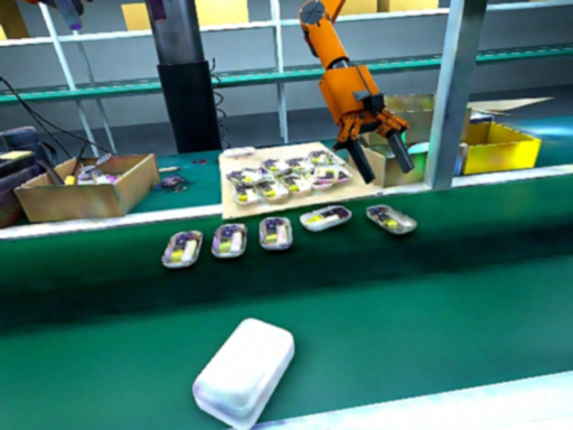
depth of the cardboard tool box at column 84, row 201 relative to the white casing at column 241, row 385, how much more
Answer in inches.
12.9 in
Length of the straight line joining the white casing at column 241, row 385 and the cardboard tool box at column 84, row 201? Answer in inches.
19.8 in
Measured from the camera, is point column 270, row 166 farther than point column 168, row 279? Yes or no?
Yes
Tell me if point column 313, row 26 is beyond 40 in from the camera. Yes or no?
No
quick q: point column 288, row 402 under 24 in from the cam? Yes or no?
Yes
